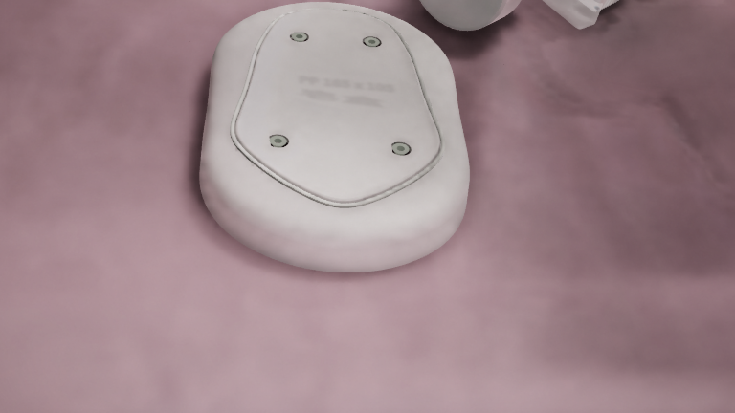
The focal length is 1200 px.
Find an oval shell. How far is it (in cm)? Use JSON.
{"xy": [303, 191], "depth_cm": 44.4}
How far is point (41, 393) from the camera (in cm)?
38.7
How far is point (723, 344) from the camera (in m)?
0.439
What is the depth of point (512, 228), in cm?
47.5
